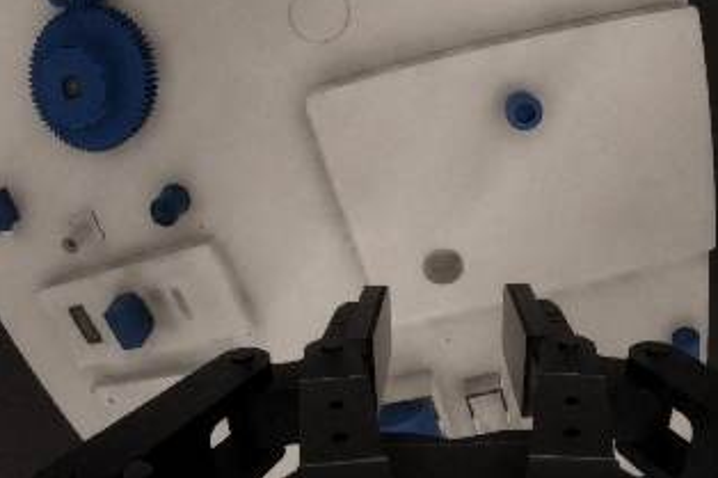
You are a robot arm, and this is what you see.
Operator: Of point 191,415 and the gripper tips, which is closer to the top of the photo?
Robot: The gripper tips
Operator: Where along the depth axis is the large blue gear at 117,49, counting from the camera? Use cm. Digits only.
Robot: 19.0
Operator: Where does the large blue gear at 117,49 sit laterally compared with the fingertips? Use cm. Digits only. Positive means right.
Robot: -12.8
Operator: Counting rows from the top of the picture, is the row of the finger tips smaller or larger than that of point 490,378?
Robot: Smaller
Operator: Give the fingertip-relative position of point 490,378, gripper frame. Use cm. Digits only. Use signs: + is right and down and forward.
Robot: (2.4, 7.5, 9.8)
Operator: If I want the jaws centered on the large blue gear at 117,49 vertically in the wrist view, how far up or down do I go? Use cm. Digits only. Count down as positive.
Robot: -8.5
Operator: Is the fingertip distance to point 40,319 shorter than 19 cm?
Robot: No
